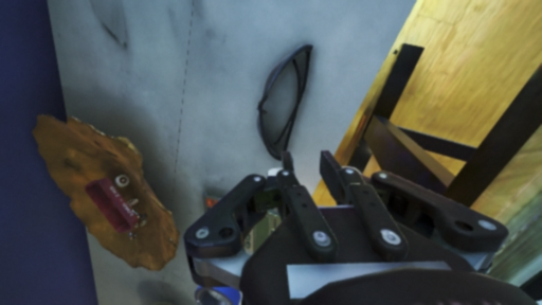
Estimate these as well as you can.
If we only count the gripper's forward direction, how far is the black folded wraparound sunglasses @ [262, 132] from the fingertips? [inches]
Roughly 2.3 inches ahead of the tips.
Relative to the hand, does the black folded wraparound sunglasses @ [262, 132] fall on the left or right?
My answer: left.
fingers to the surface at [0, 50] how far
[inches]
I estimate 17.1 inches.
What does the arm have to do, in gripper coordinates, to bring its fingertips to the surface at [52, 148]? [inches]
It's 15.7 inches left, 2.0 inches down and 6.5 inches forward in the gripper's frame.
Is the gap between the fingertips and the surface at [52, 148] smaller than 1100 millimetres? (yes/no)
yes
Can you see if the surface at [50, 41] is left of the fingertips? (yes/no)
yes
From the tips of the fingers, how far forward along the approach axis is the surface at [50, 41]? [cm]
20.7 centimetres along the approach axis.
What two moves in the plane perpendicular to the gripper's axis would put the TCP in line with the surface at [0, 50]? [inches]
You'd move 15.5 inches left and 3.9 inches up.
